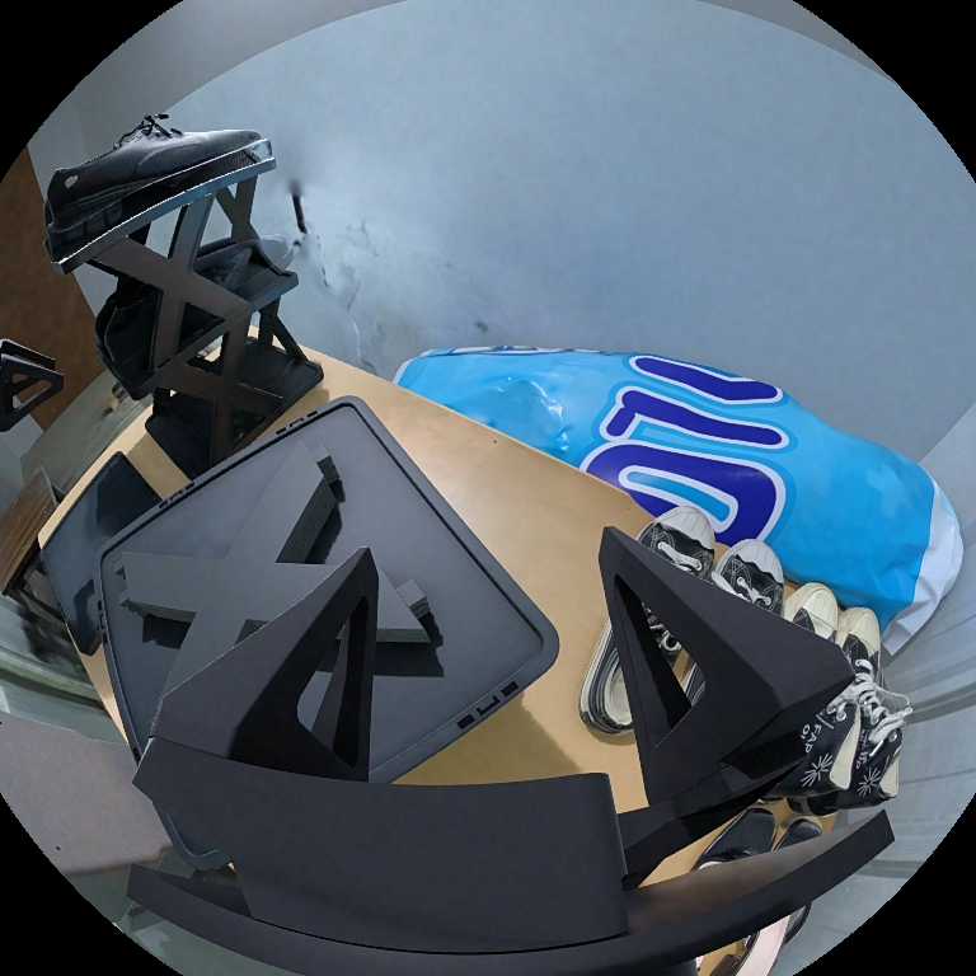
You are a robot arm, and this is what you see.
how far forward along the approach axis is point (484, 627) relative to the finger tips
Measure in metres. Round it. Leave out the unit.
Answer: 0.04
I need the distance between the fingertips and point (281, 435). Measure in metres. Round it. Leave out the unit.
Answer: 0.22
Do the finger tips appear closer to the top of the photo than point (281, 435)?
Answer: no
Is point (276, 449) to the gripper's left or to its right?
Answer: left
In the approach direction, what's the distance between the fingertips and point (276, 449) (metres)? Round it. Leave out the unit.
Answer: 0.16
